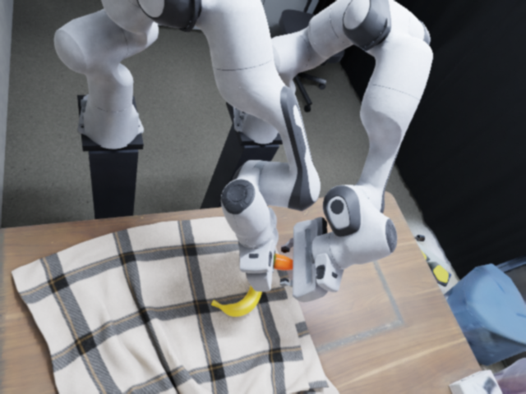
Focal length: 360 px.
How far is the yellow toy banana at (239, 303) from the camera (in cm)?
95.1
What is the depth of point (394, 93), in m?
0.70
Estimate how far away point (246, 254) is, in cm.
77.2
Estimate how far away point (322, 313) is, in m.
1.04
